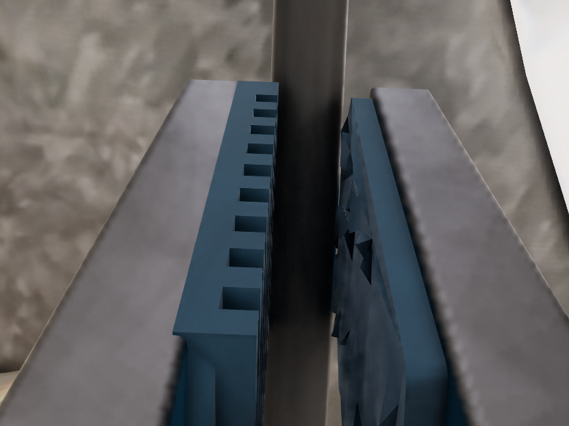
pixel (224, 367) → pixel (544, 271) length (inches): 8
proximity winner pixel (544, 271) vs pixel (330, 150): pixel (330, 150)
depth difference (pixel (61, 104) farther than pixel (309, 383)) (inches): 6
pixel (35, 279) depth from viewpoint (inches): 9
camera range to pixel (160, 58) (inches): 9
